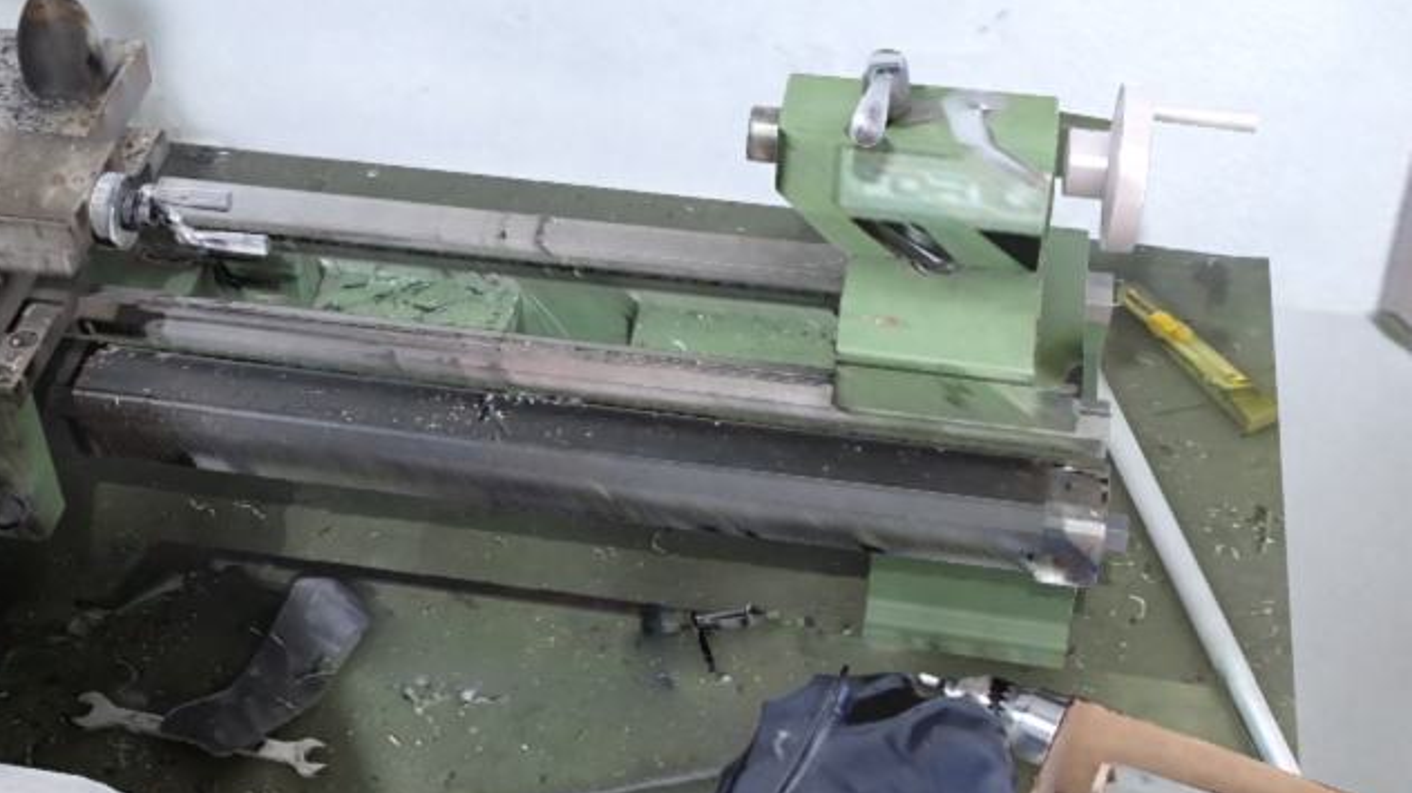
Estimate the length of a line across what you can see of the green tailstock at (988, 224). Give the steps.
Actual span: about 15.9 cm
Opposite edges: (962, 419), (1007, 91)
Span in pixels = sqrt((1007 - 962)^2 + (419 - 91)^2) = 331 px
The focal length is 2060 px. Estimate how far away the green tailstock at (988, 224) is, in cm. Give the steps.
Depth = focal length * actual span / span in pixels = 2060 * 15.9 / 331 = 99.0 cm
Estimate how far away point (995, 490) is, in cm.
100.0
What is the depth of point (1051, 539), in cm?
99.6
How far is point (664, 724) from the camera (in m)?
1.09
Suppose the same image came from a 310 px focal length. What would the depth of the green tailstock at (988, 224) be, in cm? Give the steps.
Depth = focal length * actual span / span in pixels = 310 * 15.9 / 331 = 14.9 cm
